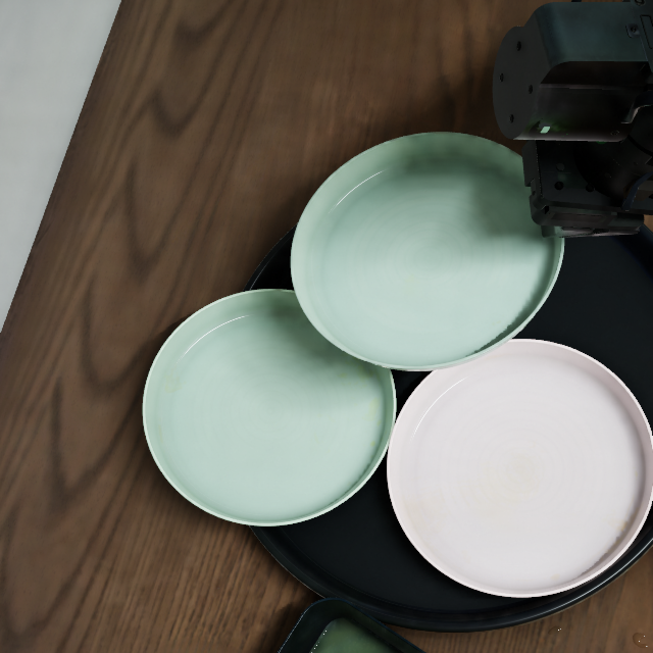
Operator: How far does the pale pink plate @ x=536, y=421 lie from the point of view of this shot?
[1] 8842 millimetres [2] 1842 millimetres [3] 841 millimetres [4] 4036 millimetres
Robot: 3
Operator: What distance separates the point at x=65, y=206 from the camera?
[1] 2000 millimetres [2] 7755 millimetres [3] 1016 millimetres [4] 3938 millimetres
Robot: 3
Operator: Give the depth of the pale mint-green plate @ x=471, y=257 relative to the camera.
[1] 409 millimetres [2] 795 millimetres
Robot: 2
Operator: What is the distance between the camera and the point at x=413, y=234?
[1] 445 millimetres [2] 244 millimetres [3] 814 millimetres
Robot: 3
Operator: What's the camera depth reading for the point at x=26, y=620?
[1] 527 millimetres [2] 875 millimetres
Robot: 2
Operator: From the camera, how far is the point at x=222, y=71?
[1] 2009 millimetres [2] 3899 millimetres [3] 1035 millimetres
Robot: 3
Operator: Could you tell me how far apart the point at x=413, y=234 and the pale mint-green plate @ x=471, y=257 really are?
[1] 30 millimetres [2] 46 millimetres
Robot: 2
